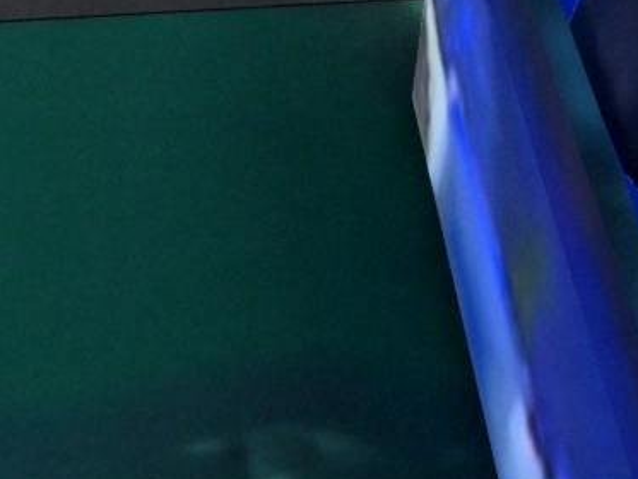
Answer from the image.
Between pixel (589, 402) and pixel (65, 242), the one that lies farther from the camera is pixel (65, 242).
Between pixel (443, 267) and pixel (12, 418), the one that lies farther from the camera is pixel (443, 267).
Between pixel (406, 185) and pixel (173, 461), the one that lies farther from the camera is pixel (406, 185).
